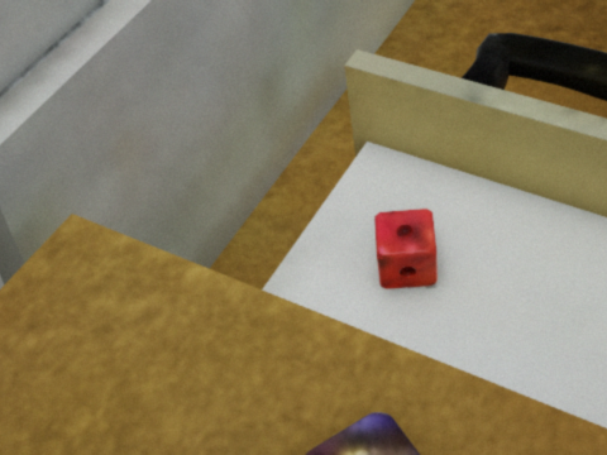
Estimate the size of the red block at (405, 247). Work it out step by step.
True size: about 4.4 cm
Edge pixels: (403, 211), (409, 286)
Size in pixels = sqrt((409 - 403)^2 + (286 - 211)^2) = 75 px
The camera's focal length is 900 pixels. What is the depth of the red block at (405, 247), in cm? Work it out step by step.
Distance = focal length * true size / size in pixels = 900 * 4.4 / 75 = 52.8 cm
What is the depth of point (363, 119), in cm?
58.7
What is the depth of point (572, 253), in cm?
52.7
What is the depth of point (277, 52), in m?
0.644
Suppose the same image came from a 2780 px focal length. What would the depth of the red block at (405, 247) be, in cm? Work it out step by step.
Distance = focal length * true size / size in pixels = 2780 * 4.4 / 75 = 163.1 cm
